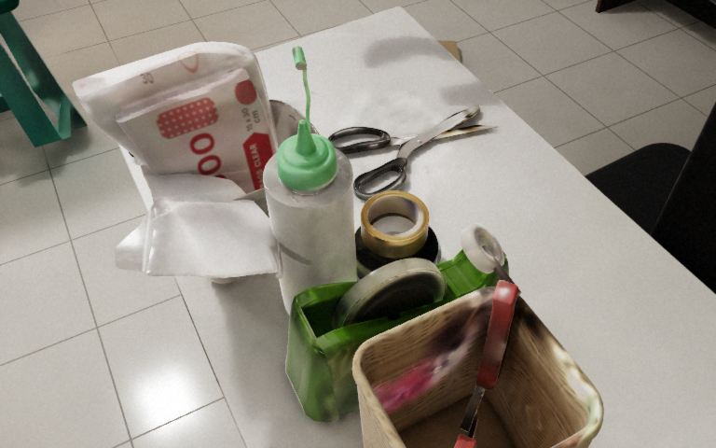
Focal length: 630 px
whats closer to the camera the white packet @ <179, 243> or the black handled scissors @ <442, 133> The white packet
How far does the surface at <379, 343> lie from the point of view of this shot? 16.5 inches
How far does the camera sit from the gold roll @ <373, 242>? 23.3 inches
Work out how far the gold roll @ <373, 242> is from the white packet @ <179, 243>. 7.2 inches
